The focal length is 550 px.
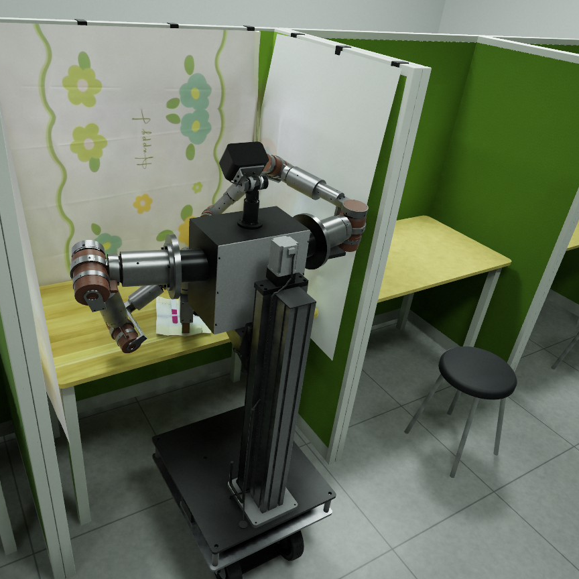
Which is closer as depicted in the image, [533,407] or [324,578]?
[324,578]

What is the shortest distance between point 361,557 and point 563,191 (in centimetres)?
181.7

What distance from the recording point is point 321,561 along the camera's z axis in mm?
2046

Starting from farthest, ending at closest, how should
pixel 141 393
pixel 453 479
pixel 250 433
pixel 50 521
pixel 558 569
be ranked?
pixel 141 393
pixel 453 479
pixel 558 569
pixel 50 521
pixel 250 433

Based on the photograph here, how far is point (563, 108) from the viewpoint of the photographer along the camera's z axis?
2.475 meters

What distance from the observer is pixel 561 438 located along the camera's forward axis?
278.0 cm

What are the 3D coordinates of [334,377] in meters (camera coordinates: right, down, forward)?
(0.185, 0.368, 2.280)

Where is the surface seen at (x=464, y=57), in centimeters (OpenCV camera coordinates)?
(86.4, -115.1, 277.3)

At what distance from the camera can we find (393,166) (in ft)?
5.759

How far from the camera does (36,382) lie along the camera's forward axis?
55.97 inches

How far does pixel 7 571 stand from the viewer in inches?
73.35

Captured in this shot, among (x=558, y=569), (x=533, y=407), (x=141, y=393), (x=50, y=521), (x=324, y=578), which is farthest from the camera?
(x=533, y=407)

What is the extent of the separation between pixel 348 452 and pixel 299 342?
1.294m

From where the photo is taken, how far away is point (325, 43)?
191.6 centimetres

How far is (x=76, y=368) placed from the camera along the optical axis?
1.711 metres

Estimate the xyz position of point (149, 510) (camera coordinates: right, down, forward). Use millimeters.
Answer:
(-555, 881, 2139)

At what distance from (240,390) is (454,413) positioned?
1110 mm

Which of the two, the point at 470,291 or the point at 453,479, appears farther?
the point at 470,291

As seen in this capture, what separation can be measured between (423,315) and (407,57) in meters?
1.542

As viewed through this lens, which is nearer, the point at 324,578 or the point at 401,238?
the point at 324,578

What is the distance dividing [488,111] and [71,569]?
8.925ft

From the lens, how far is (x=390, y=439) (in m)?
2.636

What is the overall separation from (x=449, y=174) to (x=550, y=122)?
0.618 m
